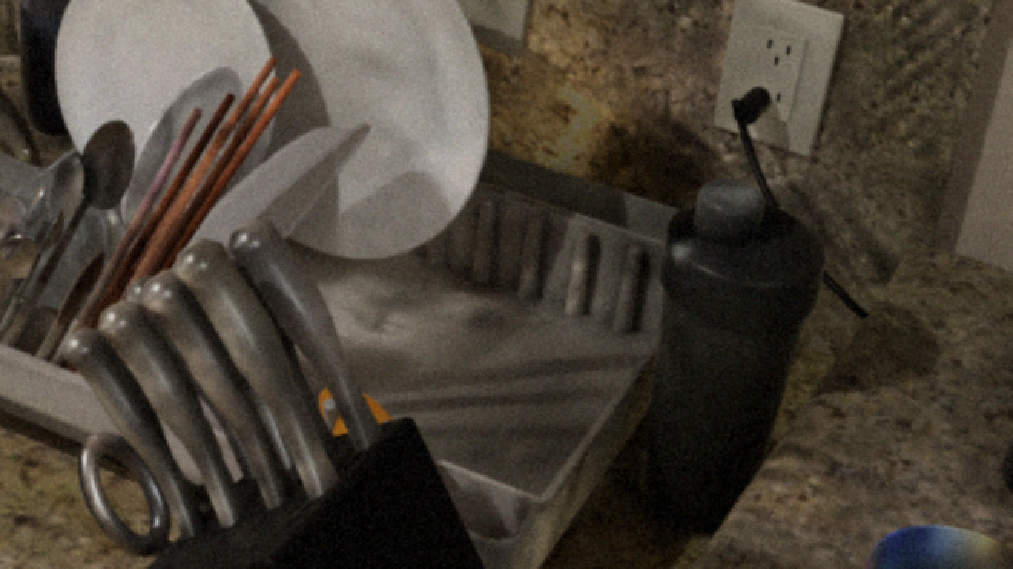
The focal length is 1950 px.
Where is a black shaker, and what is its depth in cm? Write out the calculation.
Location: (729, 324)
Endpoints: (657, 343), (790, 373)
Apparent span = sqrt((790 - 657)**2 + (373 - 343)**2) = 136 px
Physical span ~ 8.2 cm
Distance from the camera = focal length * physical span / apparent span = 1950 * 8.2 / 136 = 117.6 cm
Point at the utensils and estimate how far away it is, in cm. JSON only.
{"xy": [108, 151], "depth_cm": 115.9}
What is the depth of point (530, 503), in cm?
111.6
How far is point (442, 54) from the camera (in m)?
1.311
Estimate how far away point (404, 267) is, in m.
1.440
